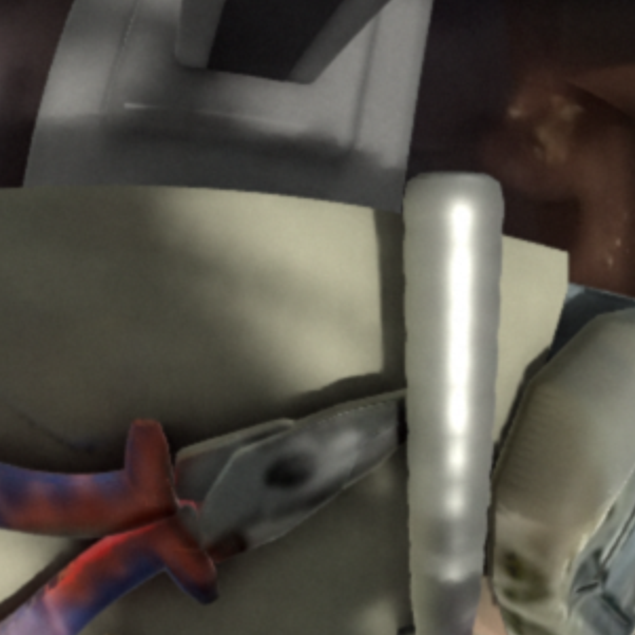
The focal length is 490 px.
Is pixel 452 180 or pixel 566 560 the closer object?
pixel 452 180

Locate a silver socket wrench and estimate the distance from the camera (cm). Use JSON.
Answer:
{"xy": [458, 249], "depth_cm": 7.5}

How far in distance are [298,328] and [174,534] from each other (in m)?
0.052

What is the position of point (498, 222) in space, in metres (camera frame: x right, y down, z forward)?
(0.029, -0.017, 0.077)

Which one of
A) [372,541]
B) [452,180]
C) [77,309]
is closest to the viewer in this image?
[452,180]

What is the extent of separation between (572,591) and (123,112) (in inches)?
22.56

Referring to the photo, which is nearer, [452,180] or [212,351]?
[452,180]

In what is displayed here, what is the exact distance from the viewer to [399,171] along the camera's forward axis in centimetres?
63.4

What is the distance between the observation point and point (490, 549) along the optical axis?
0.124 m

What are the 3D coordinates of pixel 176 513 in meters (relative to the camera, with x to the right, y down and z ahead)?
(-0.030, 0.038, 0.091)

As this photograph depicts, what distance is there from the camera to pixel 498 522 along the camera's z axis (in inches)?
4.70

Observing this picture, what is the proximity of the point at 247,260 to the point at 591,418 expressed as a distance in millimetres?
92

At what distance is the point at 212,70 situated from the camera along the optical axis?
508mm

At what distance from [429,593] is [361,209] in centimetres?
9.1

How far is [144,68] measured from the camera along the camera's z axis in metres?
0.485

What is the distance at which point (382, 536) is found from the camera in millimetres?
120

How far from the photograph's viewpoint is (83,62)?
49.8cm

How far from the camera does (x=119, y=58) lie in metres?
0.503
